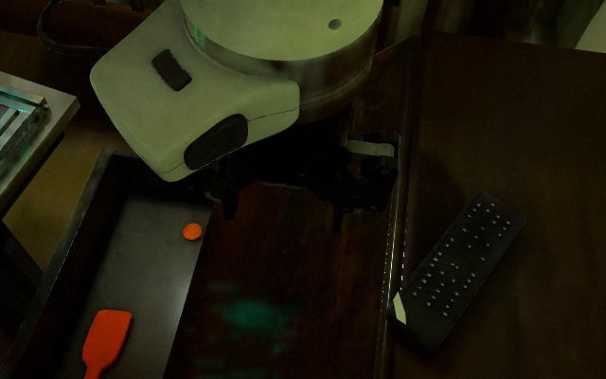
Give an estimate of the distance between pixel (x=506, y=242) and pixel (x=67, y=186). Use meters. Tell me briefly. The distance separating pixel (x=506, y=242) and pixel (x=67, y=186) is roughly 1.58 m.
Give an estimate of the distance between pixel (x=276, y=23) and the black remote near (x=487, y=221). Use meters. Use a full sentence. Between pixel (x=276, y=23) and the black remote near (x=487, y=221), the distance is 0.38 m.
From where this photo was taken, how far away is the black remote near (x=487, y=221)? Use meters. Use a full sentence. The black remote near (x=487, y=221) has a depth from the camera of 0.55 m.
Is pixel (x=556, y=320) less than 1 m out from the lens? Write 1 for yes and 0 for no. 1
Pixel (x=556, y=320) is how far from pixel (x=55, y=27)? Use meters. Tell me briefly. distance from pixel (x=55, y=27) to pixel (x=556, y=320) is roughly 1.45 m
Pixel (x=209, y=91) — depth? Use meters. Use a full sentence. From the look of it, pixel (x=209, y=91) is 0.24 m from the camera.
